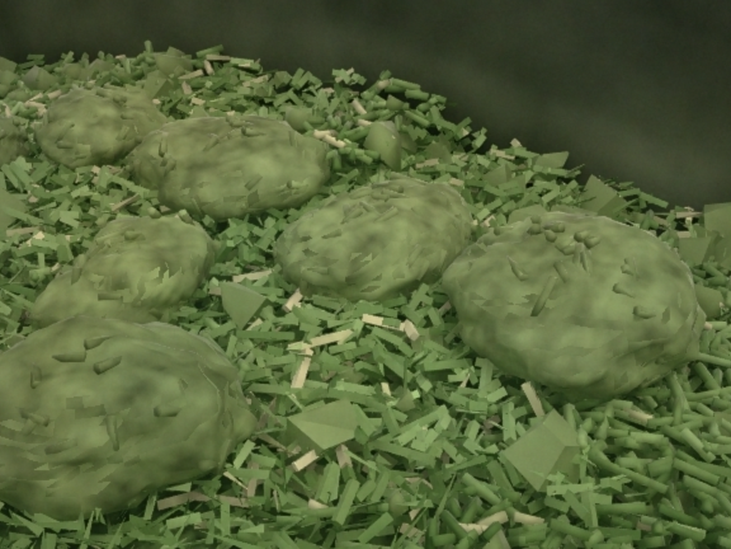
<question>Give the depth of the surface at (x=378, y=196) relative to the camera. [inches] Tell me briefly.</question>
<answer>Its depth is about 8.4 in.</answer>
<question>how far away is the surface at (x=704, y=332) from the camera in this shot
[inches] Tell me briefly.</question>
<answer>Depth: 7.6 in.</answer>
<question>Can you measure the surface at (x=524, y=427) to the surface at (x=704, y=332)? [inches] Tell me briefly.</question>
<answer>The distance is about 1.7 in.</answer>
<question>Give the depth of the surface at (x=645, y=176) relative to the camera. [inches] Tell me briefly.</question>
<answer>That's 9.1 in.</answer>
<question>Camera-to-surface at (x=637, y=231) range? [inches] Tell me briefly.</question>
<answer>Estimated at 7.5 in.</answer>
